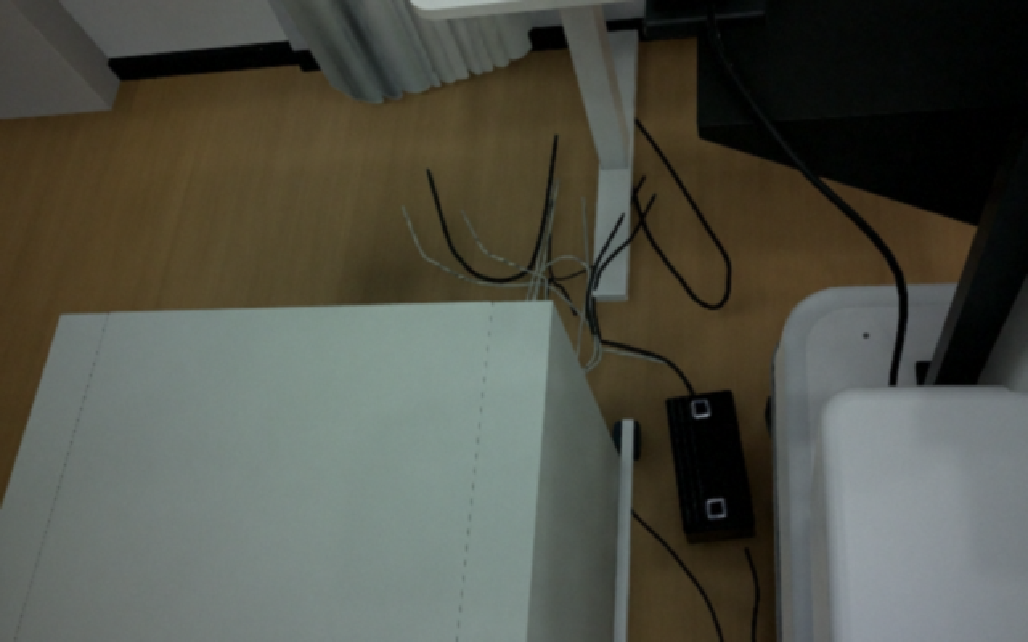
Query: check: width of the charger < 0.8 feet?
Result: yes
